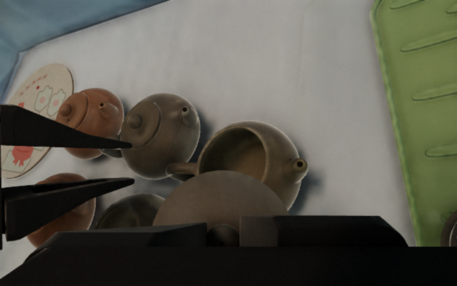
The forward offset of the dark brown teapot lid seen at <135, 123> from the gripper's fingertips along the tool axis is sixteen centimetres.
The camera is separated from the dark brown teapot seen at <176, 125> by twenty-eight centimetres.
In the left-right direction, the red brown teapot lid seen at <66, 117> is displaced from the claw by seventeen centimetres to the left.
Aligning the claw with the dark brown teapot seen at <176, 125> in the gripper frame takes four centimetres to the left and two centimetres up.
The approach depth from the fingertips to the red brown teapot lid seen at <66, 117> is about twenty-three centimetres.
In my own camera frame, to point at the red brown teapot lid seen at <66, 117> I have to go up.
The planar move that aligns the end effector with the dark brown teapot lid seen at <135, 123> is eight centimetres to the left and three centimetres up.
